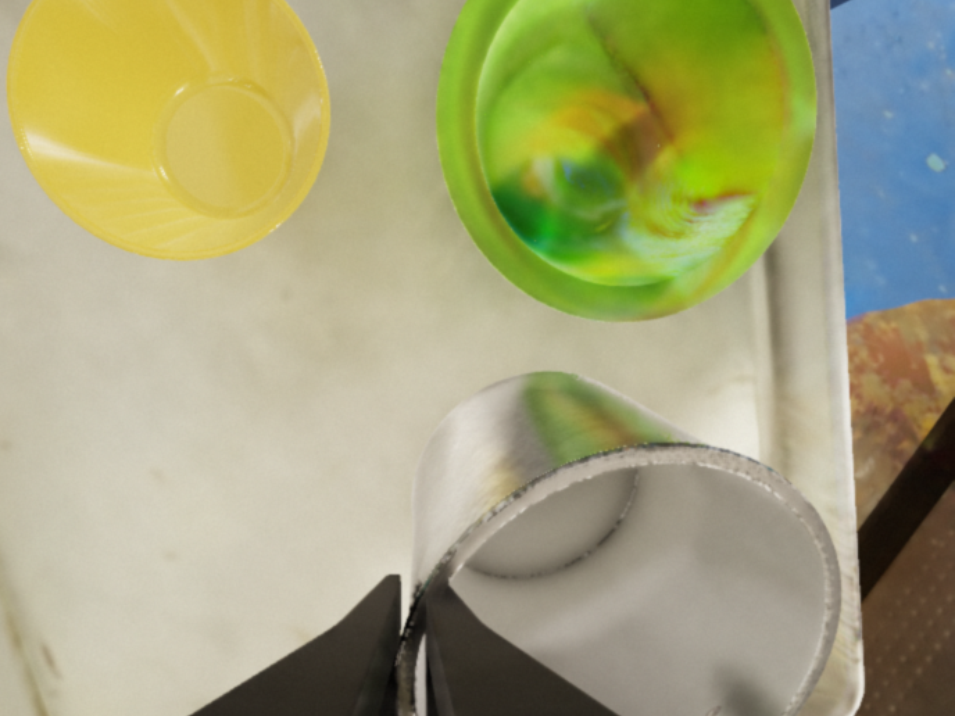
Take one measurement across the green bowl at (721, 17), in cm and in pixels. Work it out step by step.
Actual span ≈ 13.8 cm
Edge pixels: (435, 111), (815, 111)
Span in the image = 815 - 435 = 380 px
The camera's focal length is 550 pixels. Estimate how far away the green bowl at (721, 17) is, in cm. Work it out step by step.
Distance = focal length × actual span / span in the image = 550 × 13.8 / 380 = 20.0 cm
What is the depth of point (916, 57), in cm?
112.0
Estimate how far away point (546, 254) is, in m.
0.24
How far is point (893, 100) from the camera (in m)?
1.13
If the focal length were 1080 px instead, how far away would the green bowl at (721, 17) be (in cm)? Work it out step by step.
Distance = focal length × actual span / span in the image = 1080 × 13.8 / 380 = 39.2 cm
